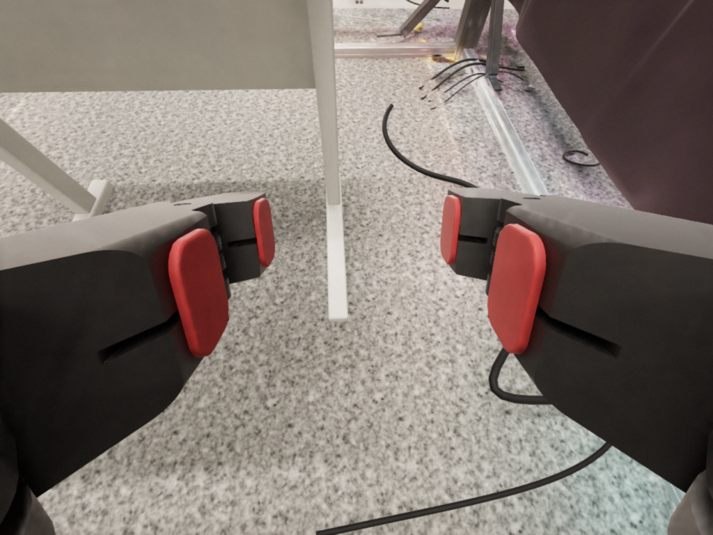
Between pixel (323, 150) and pixel (454, 214), what's the distance?
1: 30 centimeters
2: 62 centimeters
3: 7 centimeters
4: 14 centimeters
=> 2
Compute the norm of the vector from pixel (532, 211) to pixel (338, 250).
1: 71 centimeters
2: 115 centimeters
=> 1
What's the as-the-crow-flies distance from pixel (202, 10) to pixel (477, 237)?
1: 42 centimeters
2: 61 centimeters
=> 2
distance camera pixel (323, 150)
1: 68 centimeters
2: 134 centimeters
=> 1
What distance separates pixel (477, 237) from the camera?
1: 14 centimeters
2: 8 centimeters
=> 1
Could you check if pixel (168, 51) is closer to the camera than 30 centimeters?
1: No
2: Yes
=> 1
Is pixel (454, 214) located more distant from the camera compared to pixel (338, 250)?
1: No
2: Yes
=> 1
